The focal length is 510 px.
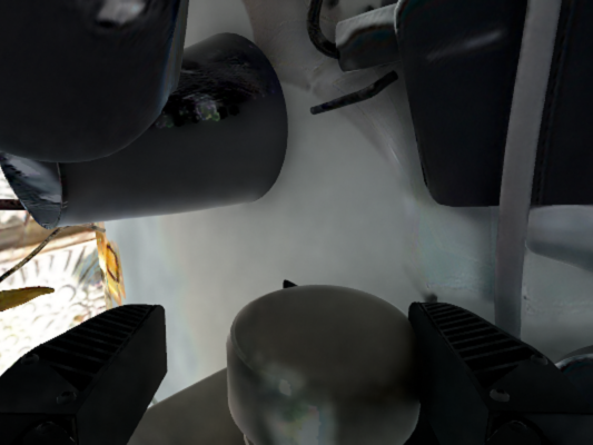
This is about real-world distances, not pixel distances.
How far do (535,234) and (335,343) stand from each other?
0.07m

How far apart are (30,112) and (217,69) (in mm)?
149

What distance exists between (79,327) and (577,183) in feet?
0.46

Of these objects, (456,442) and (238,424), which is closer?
(456,442)

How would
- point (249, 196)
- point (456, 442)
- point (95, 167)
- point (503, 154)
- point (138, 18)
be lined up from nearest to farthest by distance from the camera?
1. point (138, 18)
2. point (456, 442)
3. point (503, 154)
4. point (95, 167)
5. point (249, 196)

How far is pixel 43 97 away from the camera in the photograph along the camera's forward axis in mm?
70

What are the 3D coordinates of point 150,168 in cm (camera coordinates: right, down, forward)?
(-5.6, -2.1, 19.6)

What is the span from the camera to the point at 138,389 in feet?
0.47

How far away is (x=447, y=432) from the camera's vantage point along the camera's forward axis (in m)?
0.13

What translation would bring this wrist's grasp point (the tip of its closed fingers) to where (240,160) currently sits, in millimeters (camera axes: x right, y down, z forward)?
(-21, -59, 39)

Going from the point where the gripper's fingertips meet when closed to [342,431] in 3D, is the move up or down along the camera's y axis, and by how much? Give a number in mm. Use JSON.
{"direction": "down", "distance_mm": 23}

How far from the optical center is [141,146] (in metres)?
0.19

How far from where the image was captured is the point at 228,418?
187mm

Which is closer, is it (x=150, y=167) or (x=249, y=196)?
(x=150, y=167)

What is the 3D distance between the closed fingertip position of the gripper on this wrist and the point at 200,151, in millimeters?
74

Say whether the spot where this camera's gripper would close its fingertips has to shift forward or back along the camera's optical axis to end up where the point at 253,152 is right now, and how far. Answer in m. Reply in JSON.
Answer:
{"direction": "forward", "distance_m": 0.041}

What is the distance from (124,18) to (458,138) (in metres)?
0.11

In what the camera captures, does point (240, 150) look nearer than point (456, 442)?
No

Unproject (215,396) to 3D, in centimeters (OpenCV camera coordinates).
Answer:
(-3.2, 6.8, 19.8)

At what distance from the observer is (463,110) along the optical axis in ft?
0.49

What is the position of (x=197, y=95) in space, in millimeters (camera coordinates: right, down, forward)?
(-39, -51, 202)

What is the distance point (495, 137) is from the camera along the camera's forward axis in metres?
0.14

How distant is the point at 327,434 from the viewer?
13.4 cm

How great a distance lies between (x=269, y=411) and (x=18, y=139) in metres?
0.09

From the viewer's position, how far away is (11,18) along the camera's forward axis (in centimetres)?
6.2

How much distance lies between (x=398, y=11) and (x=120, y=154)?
0.352ft

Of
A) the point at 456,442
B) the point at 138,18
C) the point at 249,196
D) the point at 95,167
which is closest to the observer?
the point at 138,18
